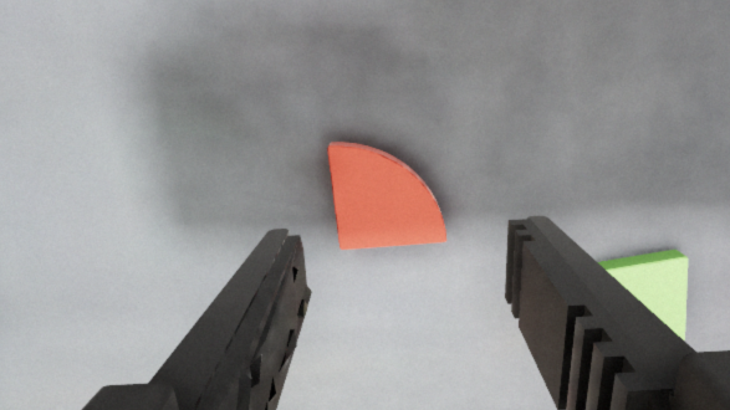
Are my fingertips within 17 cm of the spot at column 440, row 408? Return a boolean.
true
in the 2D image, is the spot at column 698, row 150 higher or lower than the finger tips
higher
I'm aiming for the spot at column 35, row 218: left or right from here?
left
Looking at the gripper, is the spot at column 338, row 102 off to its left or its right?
left
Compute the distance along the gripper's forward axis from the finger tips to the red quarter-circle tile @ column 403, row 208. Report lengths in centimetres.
around 2 cm
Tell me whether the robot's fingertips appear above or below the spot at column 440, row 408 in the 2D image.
above
